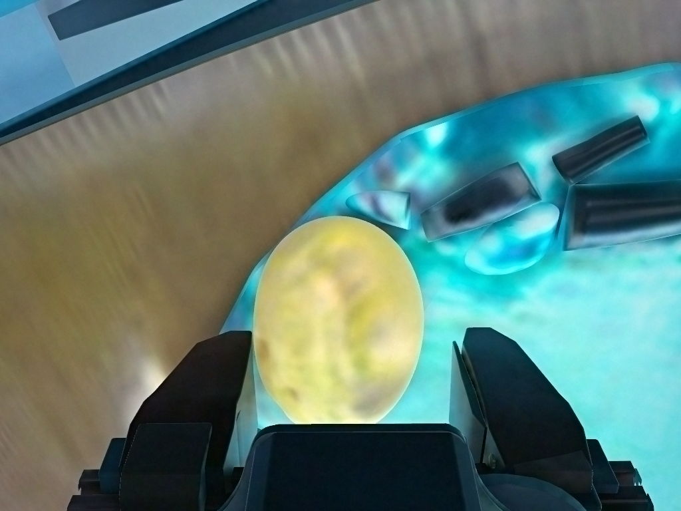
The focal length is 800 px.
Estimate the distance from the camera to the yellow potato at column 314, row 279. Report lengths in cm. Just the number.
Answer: 16.3
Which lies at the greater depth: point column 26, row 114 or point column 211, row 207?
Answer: point column 26, row 114
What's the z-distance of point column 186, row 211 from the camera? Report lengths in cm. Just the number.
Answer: 20.1
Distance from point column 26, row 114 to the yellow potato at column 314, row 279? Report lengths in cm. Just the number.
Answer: 12.9
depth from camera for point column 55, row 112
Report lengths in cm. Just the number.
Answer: 24.3
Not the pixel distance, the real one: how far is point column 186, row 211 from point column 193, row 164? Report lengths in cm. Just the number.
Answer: 1.3
